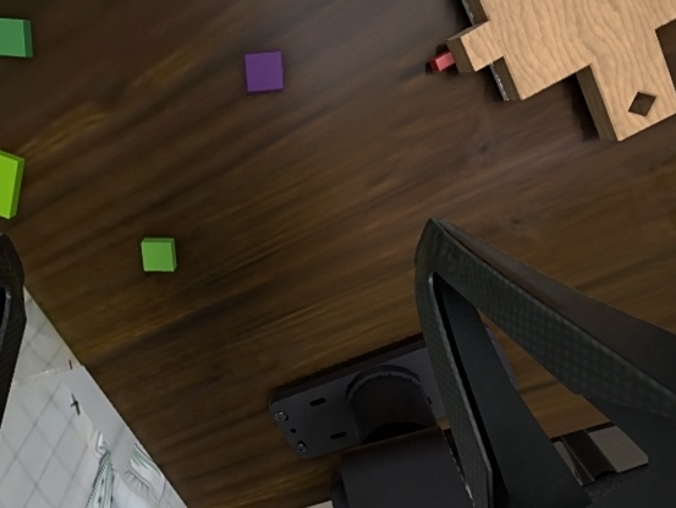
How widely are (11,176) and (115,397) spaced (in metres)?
0.245

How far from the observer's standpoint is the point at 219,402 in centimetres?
43.8

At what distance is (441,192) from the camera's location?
0.374 meters

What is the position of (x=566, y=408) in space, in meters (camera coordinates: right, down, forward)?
(0.182, 0.129, 0.469)

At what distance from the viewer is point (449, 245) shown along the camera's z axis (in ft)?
0.329

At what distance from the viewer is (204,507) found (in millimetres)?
493

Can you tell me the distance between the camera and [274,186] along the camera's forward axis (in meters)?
0.355

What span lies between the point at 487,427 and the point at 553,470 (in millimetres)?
12

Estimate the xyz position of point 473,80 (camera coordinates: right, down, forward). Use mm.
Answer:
(89, -128, 341)

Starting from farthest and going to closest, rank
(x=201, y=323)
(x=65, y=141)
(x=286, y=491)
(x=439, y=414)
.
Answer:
(x=286, y=491) → (x=439, y=414) → (x=201, y=323) → (x=65, y=141)

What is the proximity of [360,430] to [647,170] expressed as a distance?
28.3cm

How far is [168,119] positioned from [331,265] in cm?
18.4

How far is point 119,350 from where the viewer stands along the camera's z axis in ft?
1.323

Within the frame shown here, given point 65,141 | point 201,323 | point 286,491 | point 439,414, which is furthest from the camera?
point 286,491

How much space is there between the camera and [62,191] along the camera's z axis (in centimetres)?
33.3

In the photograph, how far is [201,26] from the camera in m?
0.298

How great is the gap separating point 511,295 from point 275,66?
276 mm

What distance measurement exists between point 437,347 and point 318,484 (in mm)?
440

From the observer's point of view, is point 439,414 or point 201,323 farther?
point 439,414

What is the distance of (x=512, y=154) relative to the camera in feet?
1.207

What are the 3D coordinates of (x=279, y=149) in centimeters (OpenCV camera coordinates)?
(-5.2, -8.4, 34.3)

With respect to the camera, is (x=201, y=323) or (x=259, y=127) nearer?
(x=259, y=127)
